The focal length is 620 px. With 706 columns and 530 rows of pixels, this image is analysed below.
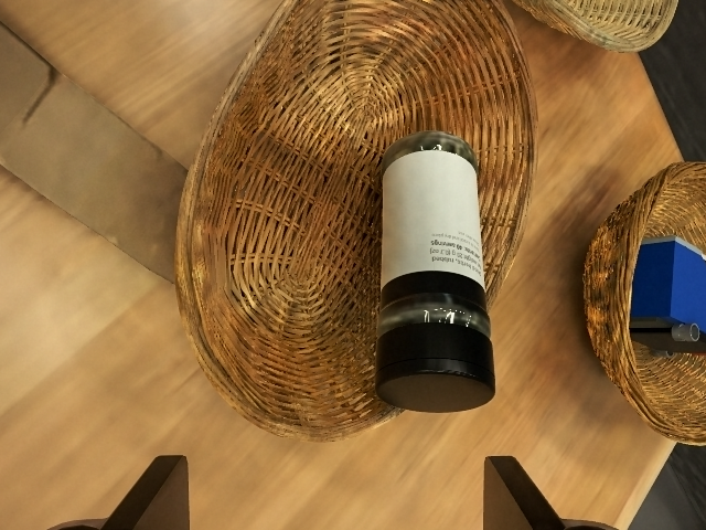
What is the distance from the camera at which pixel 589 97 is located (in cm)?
42.8

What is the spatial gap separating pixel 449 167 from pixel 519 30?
0.160m

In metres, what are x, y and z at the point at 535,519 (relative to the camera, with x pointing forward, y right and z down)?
(0.113, 0.033, 0.046)

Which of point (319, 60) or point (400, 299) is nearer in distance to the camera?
point (400, 299)

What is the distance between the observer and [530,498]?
12.1 cm

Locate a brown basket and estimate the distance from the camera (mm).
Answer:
(614,353), 353 mm

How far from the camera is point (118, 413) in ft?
0.852

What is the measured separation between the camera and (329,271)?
0.315 m

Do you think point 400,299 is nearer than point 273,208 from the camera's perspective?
Yes

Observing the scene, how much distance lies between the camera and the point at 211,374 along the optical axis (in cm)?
21.9

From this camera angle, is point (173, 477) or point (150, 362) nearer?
point (173, 477)

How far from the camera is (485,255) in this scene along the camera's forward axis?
0.310 metres

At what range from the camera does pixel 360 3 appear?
0.956 feet

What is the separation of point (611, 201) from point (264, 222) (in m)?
0.273

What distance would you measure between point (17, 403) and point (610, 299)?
28.9 centimetres

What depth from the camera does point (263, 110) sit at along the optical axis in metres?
0.286

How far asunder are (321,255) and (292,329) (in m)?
0.039

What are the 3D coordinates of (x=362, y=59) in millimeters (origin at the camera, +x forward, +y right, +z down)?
(318, 5, -105)
